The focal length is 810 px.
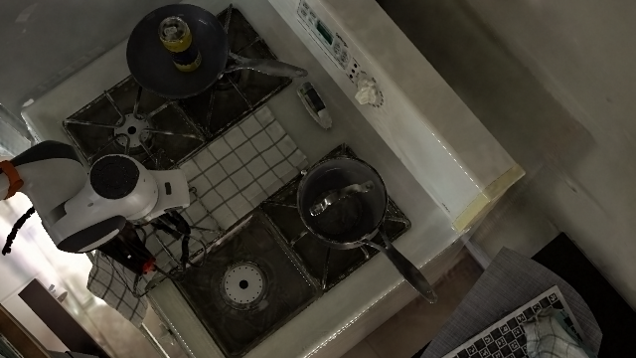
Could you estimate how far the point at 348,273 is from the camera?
158.4cm

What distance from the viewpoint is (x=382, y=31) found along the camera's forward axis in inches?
55.88

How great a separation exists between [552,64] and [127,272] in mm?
881

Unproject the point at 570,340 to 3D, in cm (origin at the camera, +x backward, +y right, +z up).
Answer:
(-158.6, 49.3, -31.5)

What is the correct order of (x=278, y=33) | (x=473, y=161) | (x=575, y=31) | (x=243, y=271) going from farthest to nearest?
(x=278, y=33), (x=243, y=271), (x=473, y=161), (x=575, y=31)

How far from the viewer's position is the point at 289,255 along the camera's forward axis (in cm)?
160.9

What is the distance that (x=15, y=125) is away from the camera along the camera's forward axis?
5.850 ft

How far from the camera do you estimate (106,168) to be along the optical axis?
1.20 metres

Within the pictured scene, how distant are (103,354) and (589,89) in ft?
5.30

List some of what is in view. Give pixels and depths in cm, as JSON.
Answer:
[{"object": "grate", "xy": [222, 231], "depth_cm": 159.2}, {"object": "can", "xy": [179, 49], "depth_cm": 155.1}, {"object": "frying pan", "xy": [141, 46], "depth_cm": 167.2}]

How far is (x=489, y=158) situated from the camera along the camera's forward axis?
4.436 ft

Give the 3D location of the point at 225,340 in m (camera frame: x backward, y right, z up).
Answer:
(-1.575, -0.180, -0.312)

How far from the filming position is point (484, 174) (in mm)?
1345

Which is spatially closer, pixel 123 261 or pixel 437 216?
pixel 123 261

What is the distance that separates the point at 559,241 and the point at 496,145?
49.6 centimetres

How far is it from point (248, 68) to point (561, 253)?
77.5 cm

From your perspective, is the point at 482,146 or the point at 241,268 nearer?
the point at 482,146

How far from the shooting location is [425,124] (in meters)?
1.38
